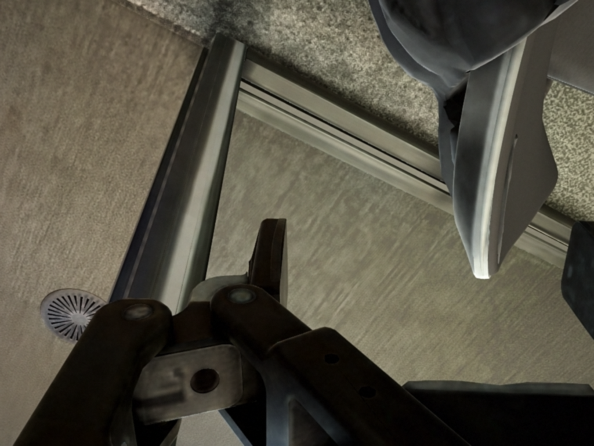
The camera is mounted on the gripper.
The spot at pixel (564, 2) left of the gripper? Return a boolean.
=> False
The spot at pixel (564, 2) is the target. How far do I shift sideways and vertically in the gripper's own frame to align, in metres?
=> Move 0.039 metres right and 0.059 metres up.
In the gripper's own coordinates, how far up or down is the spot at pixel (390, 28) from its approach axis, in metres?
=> You'd move 0.044 metres up.
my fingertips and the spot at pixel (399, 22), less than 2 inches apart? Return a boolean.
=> False
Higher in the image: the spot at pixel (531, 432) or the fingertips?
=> In the image, the fingertips appear higher than the spot at pixel (531, 432).
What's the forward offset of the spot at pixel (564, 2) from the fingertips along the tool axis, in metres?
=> 0.027 metres more.
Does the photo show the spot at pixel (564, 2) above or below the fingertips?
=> The spot at pixel (564, 2) appears above the fingertips in the photo.
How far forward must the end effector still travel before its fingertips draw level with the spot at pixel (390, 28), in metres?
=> 0.087 metres forward.
